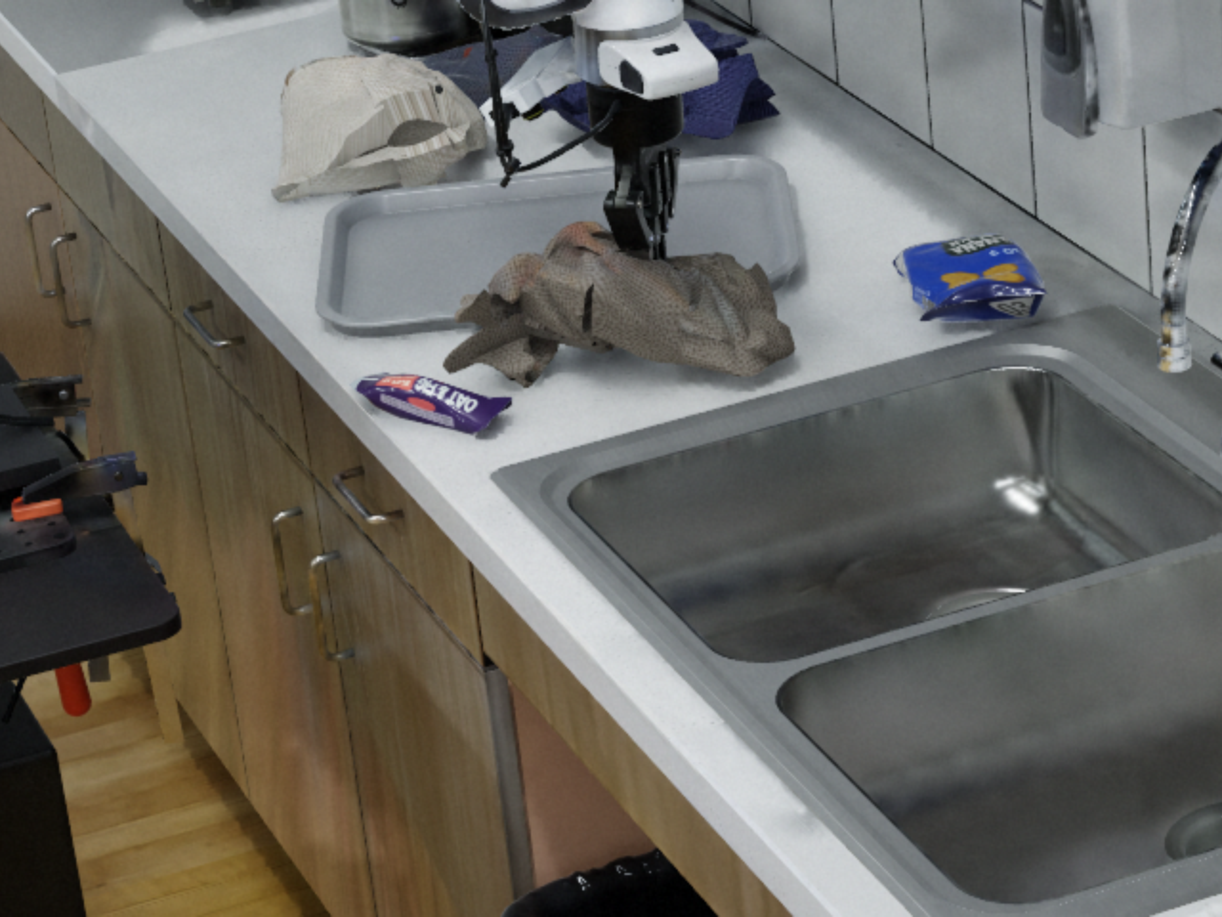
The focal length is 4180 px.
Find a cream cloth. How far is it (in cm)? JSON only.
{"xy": [331, 98], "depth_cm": 382.8}
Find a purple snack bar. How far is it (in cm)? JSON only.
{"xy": [415, 392], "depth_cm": 334.9}
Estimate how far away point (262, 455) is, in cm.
390.7
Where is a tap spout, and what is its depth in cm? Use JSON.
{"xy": [1221, 153], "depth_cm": 281.3}
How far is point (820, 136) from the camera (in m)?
3.834
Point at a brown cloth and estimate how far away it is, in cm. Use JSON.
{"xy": [608, 287], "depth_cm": 330.5}
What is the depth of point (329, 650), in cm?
385.3
